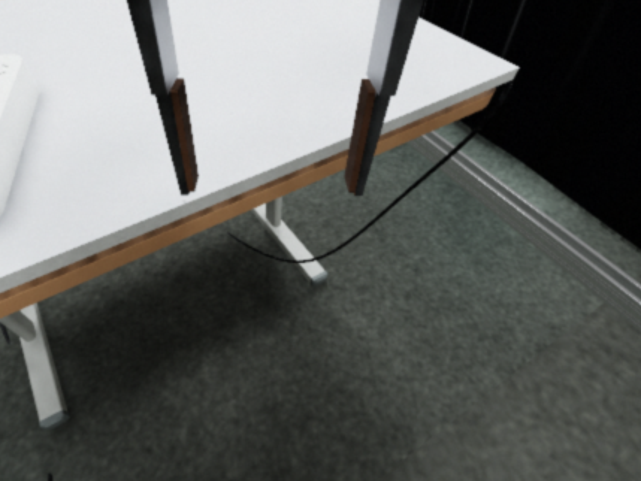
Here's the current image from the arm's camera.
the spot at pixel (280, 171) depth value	30.9cm.
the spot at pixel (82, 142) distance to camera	30.0cm.
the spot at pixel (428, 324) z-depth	97.1cm.
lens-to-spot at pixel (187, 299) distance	91.6cm.
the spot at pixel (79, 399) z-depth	70.8cm.
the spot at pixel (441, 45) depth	47.5cm.
